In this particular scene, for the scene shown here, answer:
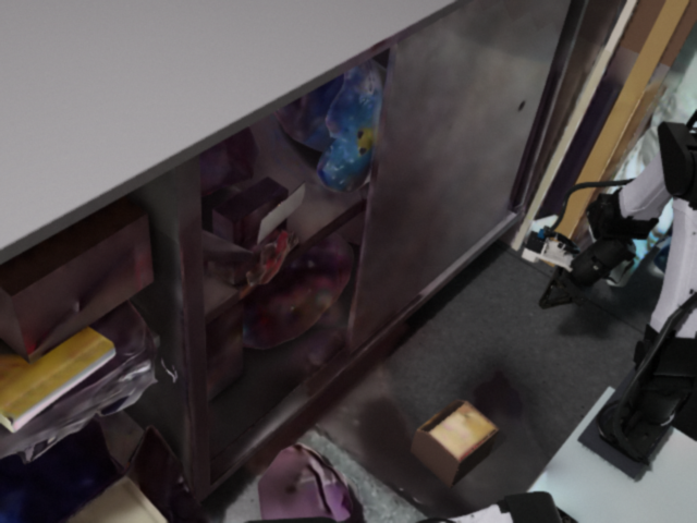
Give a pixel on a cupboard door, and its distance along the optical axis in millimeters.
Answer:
(440, 181), 1454 millimeters

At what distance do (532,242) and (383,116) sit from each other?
0.451 m

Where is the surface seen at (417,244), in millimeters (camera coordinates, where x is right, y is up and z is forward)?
(127, 31, 1527)

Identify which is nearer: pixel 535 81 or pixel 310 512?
pixel 310 512

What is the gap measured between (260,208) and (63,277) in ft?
1.051

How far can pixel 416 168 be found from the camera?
1.346 metres

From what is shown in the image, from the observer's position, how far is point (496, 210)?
5.859ft

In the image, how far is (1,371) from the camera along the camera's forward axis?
87.8cm

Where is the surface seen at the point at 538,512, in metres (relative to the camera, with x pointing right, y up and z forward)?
(0.223, -0.295, 0.978)

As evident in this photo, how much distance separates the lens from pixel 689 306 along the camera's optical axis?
3.767 ft

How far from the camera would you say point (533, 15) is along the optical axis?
54.84 inches

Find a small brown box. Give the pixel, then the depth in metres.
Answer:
(452,442), 1.471 metres

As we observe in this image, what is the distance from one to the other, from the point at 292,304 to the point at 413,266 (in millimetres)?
252

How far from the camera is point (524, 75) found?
1.504 m

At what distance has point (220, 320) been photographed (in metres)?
1.326

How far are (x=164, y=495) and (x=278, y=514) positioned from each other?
0.707 ft

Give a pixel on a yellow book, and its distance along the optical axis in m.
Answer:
(78, 353), 0.903 m

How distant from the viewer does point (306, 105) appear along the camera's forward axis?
1252 mm

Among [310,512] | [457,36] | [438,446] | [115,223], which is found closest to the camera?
[115,223]

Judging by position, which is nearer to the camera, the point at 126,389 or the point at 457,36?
the point at 126,389
